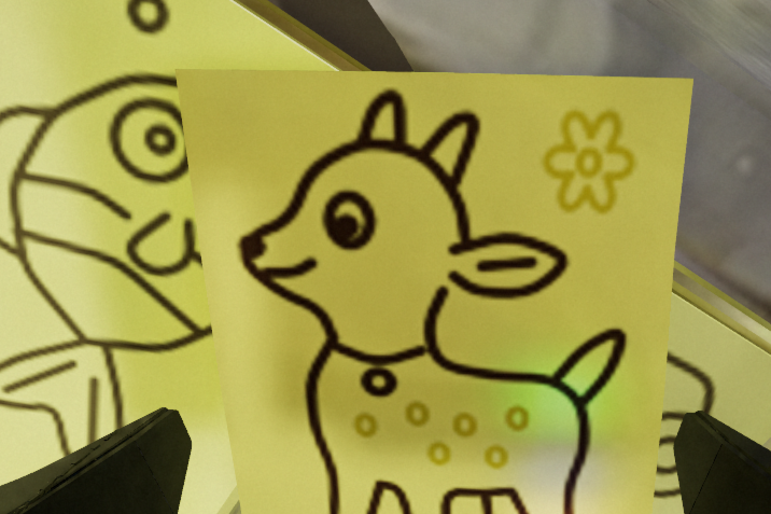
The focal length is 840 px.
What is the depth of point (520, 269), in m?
0.149
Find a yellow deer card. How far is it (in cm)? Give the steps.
Position in the image: (443, 365)
Endpoints: (213, 341), (667, 352)
Size in pixels = √((667 - 213)² + (352 - 341)²) = 454 px
Actual size ≈ 8.4 cm
Depth = focal length × actual size / size in pixels = 840 × 8.4 / 454 = 15.5 cm
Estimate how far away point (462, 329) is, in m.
0.155
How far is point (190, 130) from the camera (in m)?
0.139
